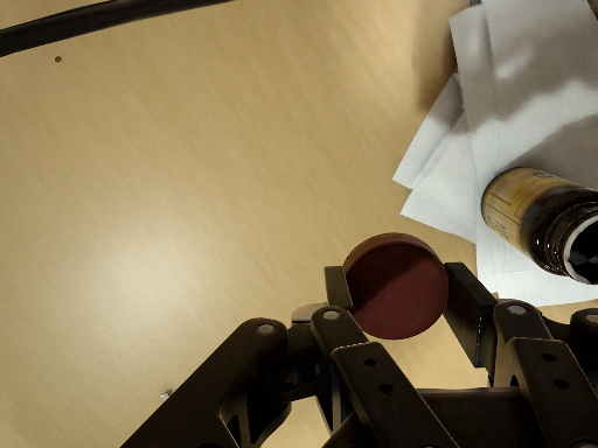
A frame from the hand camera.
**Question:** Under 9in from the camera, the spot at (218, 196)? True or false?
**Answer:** False.

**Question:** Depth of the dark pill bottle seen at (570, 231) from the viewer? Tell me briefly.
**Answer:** 7.8in.

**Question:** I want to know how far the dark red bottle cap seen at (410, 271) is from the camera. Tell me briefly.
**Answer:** Roughly 6.3in from the viewpoint.

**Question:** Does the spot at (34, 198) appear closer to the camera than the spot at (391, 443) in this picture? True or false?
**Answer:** False.

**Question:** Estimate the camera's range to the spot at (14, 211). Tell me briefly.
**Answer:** Estimated at 11.7in.

